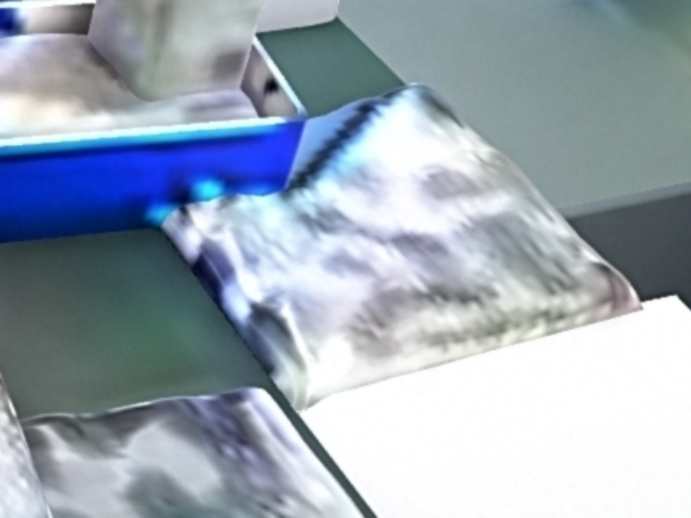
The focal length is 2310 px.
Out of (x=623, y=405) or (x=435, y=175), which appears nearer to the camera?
(x=623, y=405)

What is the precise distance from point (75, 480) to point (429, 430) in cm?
13.1

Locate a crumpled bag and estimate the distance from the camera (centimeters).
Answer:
[355,286], 80.6 centimeters

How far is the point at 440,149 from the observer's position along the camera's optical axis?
2.906ft

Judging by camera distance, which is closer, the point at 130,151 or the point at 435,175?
the point at 130,151

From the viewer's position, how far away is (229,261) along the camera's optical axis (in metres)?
0.802

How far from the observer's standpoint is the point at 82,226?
2.639 feet

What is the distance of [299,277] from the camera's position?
2.630 ft

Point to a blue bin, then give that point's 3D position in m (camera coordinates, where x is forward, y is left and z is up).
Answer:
(202,31), at (0.805, 0.050, 0.079)

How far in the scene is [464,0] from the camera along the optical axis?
120.0 cm

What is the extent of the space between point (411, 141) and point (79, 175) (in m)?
0.154

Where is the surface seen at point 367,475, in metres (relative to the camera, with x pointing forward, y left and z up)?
(0.750, -0.007, -0.070)

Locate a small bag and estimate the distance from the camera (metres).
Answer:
[202, 504], 0.704 metres

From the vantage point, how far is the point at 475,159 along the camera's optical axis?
0.882m

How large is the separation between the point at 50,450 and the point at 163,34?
166mm

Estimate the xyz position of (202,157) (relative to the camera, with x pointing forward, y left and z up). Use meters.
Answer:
(0.808, 0.050, 0.036)

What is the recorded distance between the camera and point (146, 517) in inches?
27.25

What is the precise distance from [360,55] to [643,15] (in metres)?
0.333

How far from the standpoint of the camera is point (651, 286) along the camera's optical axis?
116.4 cm
